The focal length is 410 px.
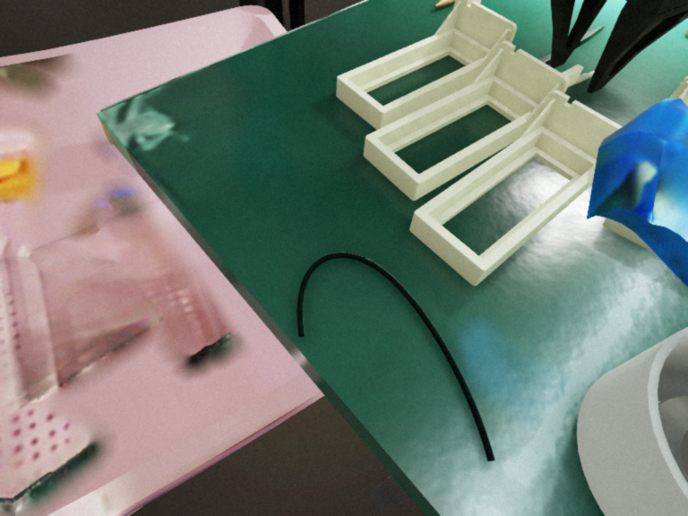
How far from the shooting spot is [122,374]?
2.177 feet

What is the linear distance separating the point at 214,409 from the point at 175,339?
0.470ft

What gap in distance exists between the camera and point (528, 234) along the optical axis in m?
0.233

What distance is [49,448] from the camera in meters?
0.599

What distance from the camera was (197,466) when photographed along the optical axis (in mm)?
325

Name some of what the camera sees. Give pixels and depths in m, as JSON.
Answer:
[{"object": "black cable", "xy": [451, 361], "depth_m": 0.203}]

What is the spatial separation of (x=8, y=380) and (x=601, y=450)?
2.626ft

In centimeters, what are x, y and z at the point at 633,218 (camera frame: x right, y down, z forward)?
(11.7, -1.6, 16.7)

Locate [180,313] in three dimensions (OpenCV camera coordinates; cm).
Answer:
(-28.7, 9.7, 72.8)

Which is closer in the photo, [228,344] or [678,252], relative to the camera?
[678,252]

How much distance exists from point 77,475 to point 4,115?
543 millimetres

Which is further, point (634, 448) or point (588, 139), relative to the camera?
point (588, 139)

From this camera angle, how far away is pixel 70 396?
0.641 metres

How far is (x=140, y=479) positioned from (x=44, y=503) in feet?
1.274

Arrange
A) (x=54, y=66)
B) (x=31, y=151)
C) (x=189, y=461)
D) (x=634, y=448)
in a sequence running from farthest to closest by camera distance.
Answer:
(x=31, y=151) > (x=54, y=66) > (x=189, y=461) > (x=634, y=448)

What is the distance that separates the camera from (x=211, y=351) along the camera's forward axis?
0.692m

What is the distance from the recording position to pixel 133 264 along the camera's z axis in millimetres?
778

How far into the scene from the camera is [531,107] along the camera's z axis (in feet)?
0.985
